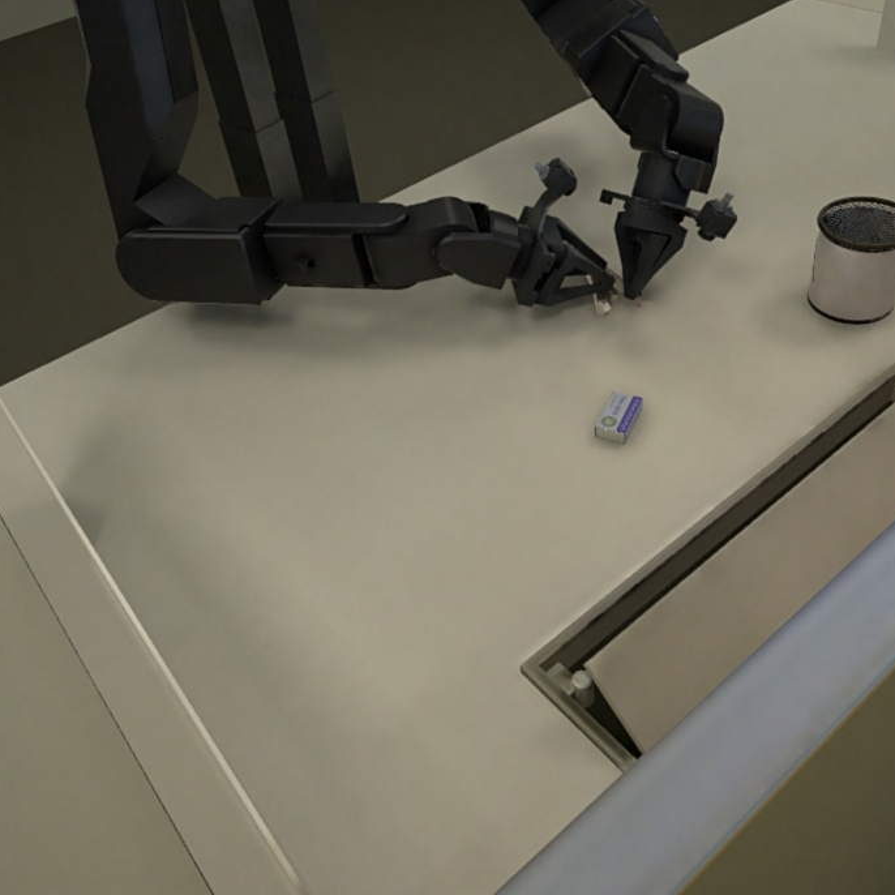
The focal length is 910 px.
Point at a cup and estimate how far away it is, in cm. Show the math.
Location: (851, 275)
Opposite edges: (855, 324), (871, 197)
Size in pixels = sqrt((871 - 855)**2 + (324 - 197)**2) = 128 px
Actual size ~ 12.7 cm
Depth = focal length * actual size / size in pixels = 910 * 12.7 / 128 = 90.3 cm
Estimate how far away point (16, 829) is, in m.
0.618
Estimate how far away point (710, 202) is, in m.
0.849
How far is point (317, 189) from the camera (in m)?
1.271
